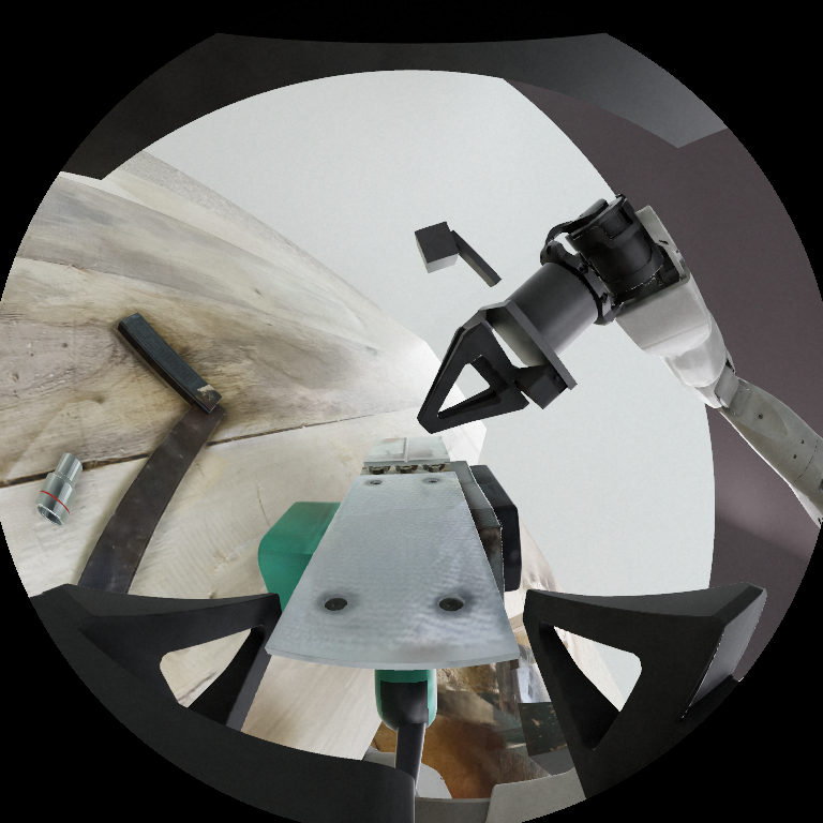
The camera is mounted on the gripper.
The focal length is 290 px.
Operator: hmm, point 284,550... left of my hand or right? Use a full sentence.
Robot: To bring the tool in line with point 284,550, nudge it left.
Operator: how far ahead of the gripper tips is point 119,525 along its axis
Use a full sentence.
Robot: To be level with point 119,525, the gripper must still advance 0.014 m.
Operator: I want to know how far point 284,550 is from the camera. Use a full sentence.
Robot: Along the camera's viewing axis, point 284,550 is 0.135 m out.
